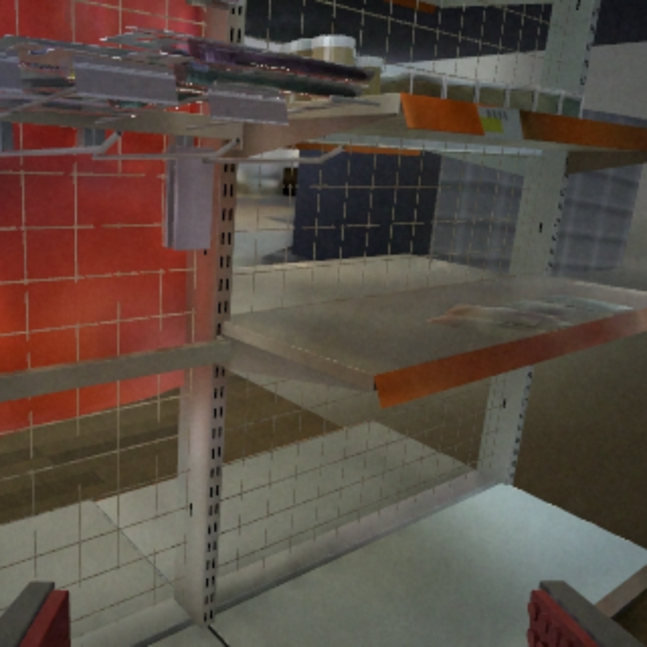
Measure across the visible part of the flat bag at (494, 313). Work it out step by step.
True size ≈ 12.9 cm
Edges: (451, 308), (539, 320)
Size in the image = sqrt((539 - 451)^2 + (320 - 308)^2) = 89 px
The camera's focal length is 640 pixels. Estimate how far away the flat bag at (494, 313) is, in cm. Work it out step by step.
Distance from the camera = focal length * true size / size in the image = 640 * 12.9 / 89 = 92.8 cm
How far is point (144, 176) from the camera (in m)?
0.875
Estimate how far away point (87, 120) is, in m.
0.697
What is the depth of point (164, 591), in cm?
112.9
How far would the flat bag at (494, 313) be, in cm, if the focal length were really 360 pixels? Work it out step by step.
Distance from the camera = focal length * true size / size in the image = 360 * 12.9 / 89 = 52.2 cm
